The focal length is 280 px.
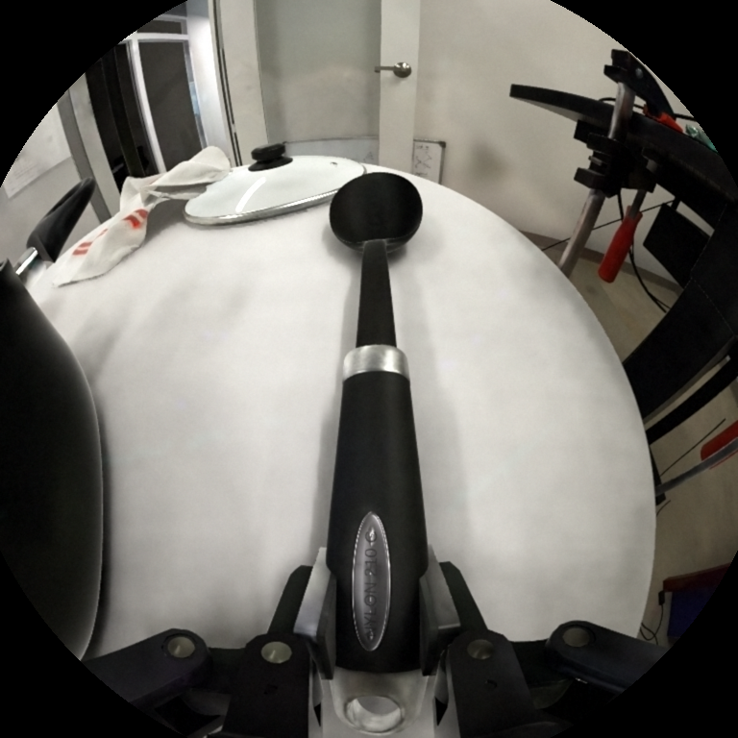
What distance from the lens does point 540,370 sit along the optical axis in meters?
0.14

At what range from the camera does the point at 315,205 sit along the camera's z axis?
0.25 m

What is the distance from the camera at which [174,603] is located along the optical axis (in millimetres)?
69

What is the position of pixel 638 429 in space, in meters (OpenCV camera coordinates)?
(0.163, 0.036, 0.113)

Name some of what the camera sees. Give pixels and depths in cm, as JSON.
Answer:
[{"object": "black spoon", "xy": [364, 523], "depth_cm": 6.3}, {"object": "white towel", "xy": [135, 206], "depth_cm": 26.2}, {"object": "clear glass lid", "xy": [247, 201], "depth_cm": 23.5}]

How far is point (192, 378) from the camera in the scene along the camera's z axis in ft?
0.44

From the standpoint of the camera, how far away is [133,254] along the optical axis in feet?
0.76

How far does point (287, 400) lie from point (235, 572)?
81mm

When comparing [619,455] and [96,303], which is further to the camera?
[96,303]

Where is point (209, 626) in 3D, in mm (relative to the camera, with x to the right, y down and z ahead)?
(-64, 103, 66)

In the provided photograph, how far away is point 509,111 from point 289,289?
173.8 cm

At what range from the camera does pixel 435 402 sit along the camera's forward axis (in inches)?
5.02

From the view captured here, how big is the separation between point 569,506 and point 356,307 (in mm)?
154

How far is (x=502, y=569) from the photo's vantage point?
0.08 meters

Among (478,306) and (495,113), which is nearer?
(478,306)

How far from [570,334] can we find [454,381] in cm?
9.8

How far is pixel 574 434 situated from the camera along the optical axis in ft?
0.38

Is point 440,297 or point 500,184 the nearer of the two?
point 440,297
